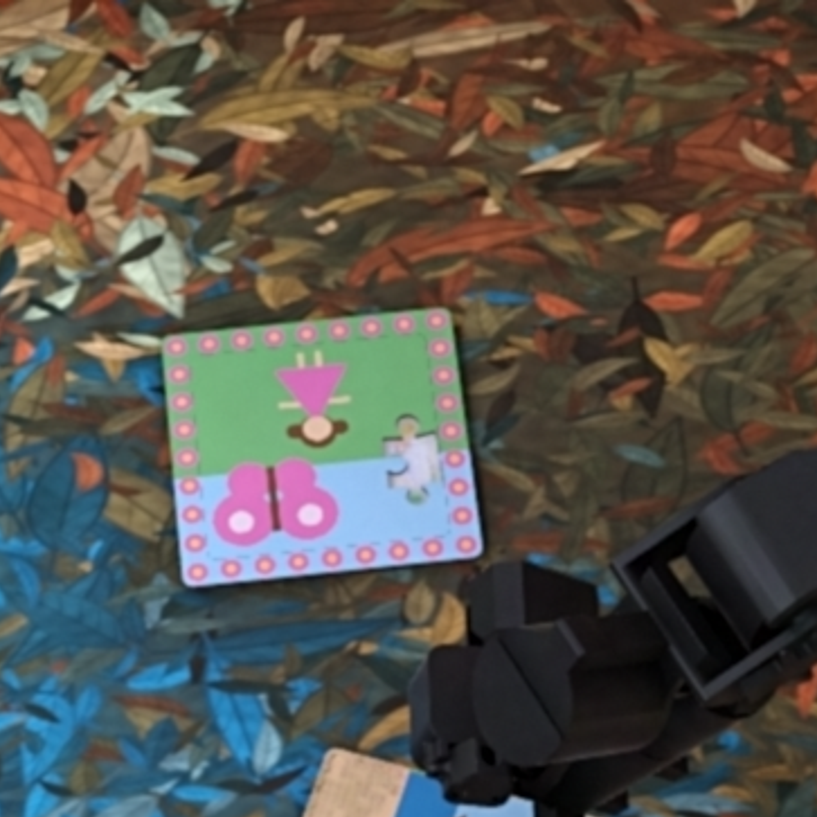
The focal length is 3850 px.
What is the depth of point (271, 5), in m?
2.067
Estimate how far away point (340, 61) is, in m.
2.046
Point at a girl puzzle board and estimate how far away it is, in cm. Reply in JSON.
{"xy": [356, 491], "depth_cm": 191.2}
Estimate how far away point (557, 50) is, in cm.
204.7
